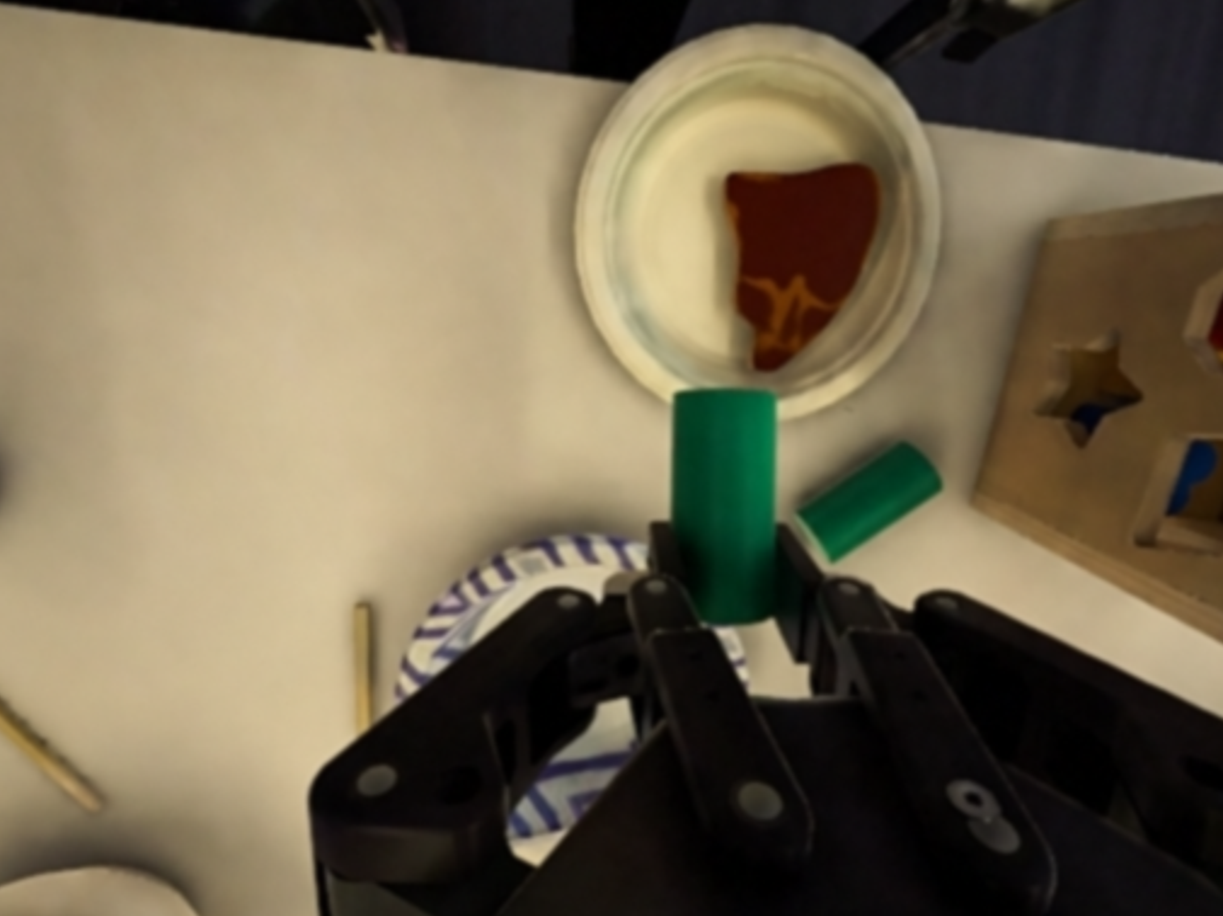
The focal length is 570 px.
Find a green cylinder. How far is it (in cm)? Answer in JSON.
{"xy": [705, 505], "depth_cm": 14.7}
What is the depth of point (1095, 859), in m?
0.066
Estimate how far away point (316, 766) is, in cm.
27.2
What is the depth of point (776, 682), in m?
0.295
